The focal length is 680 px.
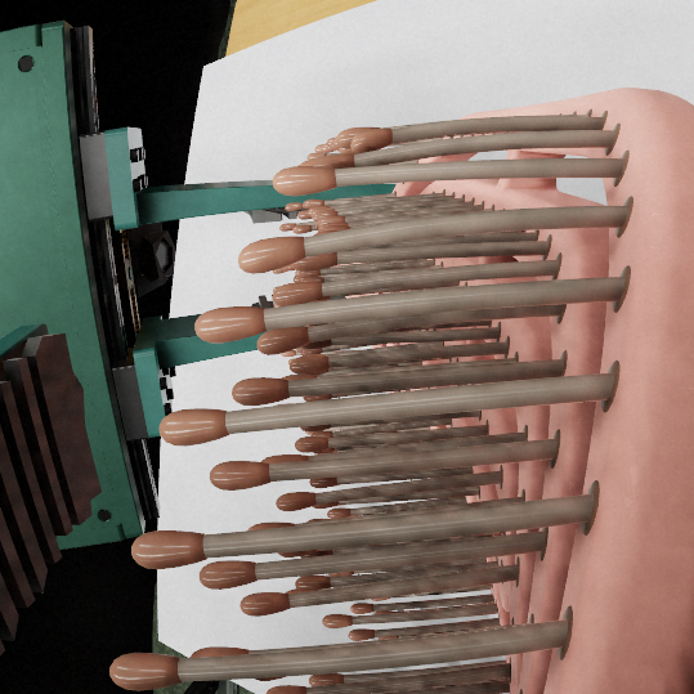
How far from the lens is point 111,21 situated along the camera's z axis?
147.4 cm

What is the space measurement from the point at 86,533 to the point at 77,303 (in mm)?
71

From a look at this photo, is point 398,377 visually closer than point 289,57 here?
Yes

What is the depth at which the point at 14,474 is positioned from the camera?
0.215 feet

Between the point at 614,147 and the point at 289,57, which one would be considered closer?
the point at 614,147

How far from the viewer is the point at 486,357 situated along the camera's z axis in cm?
7.6

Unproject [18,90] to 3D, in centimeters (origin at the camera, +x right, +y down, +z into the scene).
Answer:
(-8.4, -6.7, 15.3)

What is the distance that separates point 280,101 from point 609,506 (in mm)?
505

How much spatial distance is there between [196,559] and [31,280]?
6.52 inches

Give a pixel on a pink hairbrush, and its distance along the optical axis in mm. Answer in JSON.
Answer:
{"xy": [513, 301], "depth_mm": 28}

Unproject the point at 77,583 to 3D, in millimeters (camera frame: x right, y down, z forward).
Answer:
(-659, 546, 1476)

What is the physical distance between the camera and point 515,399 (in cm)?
2.6

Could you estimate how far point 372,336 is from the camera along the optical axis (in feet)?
0.203

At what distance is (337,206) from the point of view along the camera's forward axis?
98 mm

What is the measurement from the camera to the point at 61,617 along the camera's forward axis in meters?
1.470

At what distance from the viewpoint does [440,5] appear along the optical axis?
399 millimetres
